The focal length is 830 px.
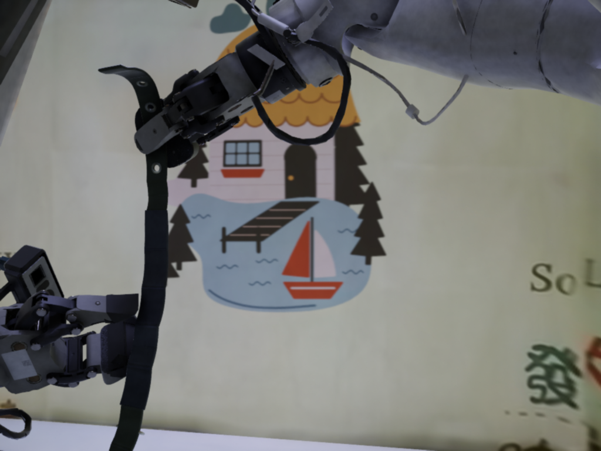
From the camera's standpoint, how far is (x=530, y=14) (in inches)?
19.38

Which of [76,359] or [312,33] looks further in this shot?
[76,359]

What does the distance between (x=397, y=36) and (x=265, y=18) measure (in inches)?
4.39

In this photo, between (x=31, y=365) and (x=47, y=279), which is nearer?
(x=31, y=365)

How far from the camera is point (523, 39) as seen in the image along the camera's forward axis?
499 mm

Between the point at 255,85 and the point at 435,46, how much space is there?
0.17 metres

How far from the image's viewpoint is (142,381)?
0.68m

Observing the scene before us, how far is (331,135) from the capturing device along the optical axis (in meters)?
0.64

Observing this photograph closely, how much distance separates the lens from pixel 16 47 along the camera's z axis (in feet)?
0.96

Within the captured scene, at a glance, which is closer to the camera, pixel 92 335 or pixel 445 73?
pixel 445 73

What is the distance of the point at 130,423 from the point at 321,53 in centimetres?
33.7

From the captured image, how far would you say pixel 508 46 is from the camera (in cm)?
51.0

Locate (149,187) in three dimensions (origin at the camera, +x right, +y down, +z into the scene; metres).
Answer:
(-0.131, -0.033, 0.718)

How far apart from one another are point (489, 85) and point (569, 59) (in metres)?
0.10

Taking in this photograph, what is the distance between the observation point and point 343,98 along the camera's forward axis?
620 millimetres

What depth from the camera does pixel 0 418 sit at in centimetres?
105.9

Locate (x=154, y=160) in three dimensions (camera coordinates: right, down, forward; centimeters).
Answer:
(-12.6, -5.6, 71.3)
